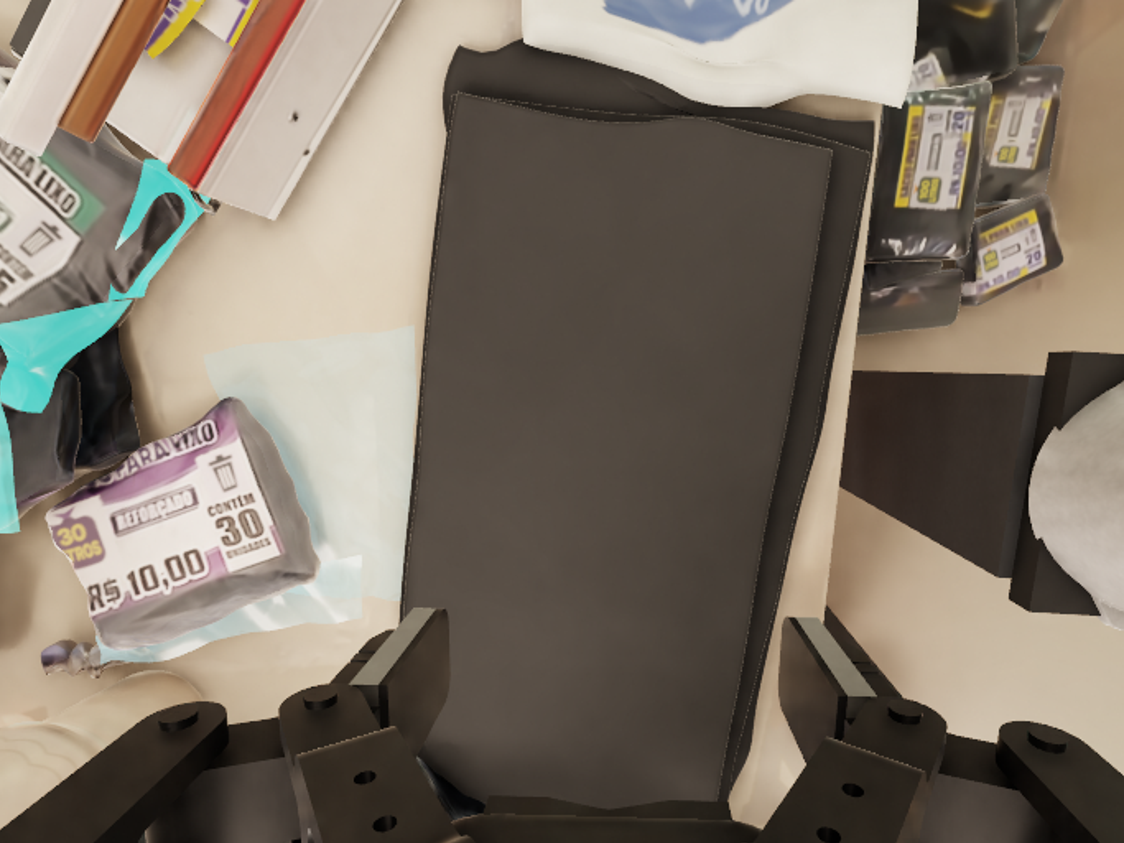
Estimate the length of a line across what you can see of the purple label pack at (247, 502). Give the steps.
Real size ~ 19.1 cm
Endpoints: (215, 352), (274, 629)
Size in pixels = sqrt((274 - 215)**2 + (629 - 352)**2) = 283 px
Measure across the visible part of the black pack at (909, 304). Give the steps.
Real size ~ 8.4 cm
Endpoints: (907, 280), (912, 329)
Size in pixels = sqrt((912 - 907)**2 + (329 - 280)**2) = 49 px
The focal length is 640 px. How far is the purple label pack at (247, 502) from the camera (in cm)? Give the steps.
Distance = focal length * real size / size in pixels = 640 * 19.1 / 283 = 43.2 cm
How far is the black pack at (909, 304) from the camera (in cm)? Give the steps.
Distance = focal length * real size / size in pixels = 640 * 8.4 / 49 = 109.7 cm
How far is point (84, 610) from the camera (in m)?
0.46
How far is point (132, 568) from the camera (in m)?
0.40
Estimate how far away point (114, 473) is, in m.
0.41
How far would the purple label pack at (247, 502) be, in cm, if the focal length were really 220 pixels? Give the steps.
Distance = focal length * real size / size in pixels = 220 * 19.1 / 283 = 14.8 cm
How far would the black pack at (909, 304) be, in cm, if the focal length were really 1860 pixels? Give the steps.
Distance = focal length * real size / size in pixels = 1860 * 8.4 / 49 = 318.9 cm
